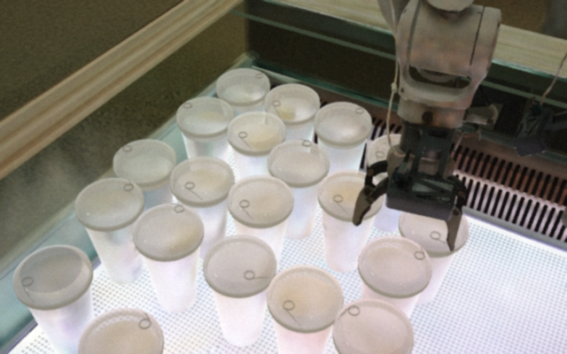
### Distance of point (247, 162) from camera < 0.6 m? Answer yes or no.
No.

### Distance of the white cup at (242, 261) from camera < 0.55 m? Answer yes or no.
No.

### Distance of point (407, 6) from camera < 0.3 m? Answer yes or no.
No.

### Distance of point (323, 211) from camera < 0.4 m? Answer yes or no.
No.

